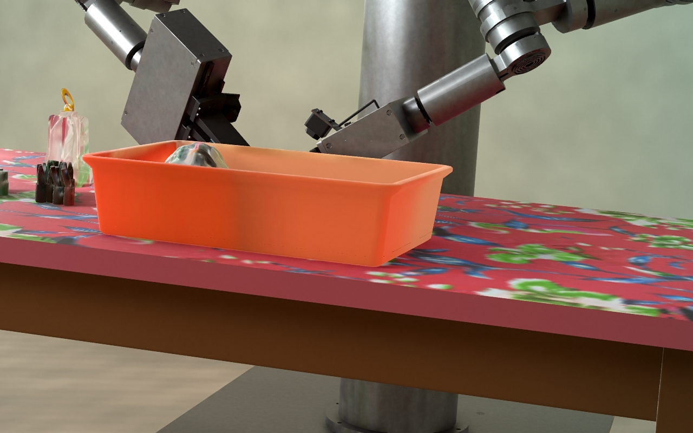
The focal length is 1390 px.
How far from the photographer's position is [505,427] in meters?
1.861

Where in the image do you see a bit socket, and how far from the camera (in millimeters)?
[56, 192], 1375 millimeters

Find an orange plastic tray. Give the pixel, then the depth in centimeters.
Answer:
(396, 218), 116.2 centimeters

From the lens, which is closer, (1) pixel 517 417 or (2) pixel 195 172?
(2) pixel 195 172

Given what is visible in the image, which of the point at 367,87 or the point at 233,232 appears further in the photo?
the point at 367,87

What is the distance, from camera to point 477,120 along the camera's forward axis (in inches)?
69.09

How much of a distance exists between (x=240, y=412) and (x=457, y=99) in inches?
25.44

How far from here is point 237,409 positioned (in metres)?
1.864

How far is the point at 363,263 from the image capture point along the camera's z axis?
1147 millimetres

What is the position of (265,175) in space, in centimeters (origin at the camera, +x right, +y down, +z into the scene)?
(-6.7, -3.4, 114.6)

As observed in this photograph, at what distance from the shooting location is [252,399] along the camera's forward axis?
1.917 meters

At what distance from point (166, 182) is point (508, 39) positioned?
1.313ft

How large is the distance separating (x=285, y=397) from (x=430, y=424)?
0.838ft

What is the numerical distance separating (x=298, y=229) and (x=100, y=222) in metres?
0.186

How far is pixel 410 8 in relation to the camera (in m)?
1.690

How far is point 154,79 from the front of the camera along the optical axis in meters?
1.484

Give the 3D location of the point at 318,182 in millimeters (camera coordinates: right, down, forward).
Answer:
(-23, -28, 1132)

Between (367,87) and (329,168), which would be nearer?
(329,168)

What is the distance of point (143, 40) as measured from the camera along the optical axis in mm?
1509
